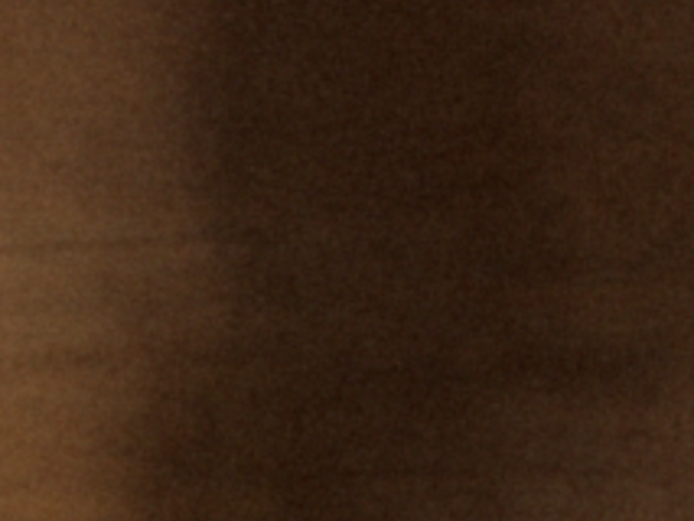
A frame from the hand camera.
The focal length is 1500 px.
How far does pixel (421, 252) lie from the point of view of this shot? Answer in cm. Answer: Around 25.5 centimetres
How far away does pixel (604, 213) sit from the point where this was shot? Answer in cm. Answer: Around 25.0 centimetres
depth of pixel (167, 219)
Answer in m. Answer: Around 0.259 metres
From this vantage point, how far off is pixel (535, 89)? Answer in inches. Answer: Around 9.8 inches
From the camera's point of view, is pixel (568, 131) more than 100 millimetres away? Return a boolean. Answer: True
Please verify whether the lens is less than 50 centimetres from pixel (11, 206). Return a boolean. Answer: True
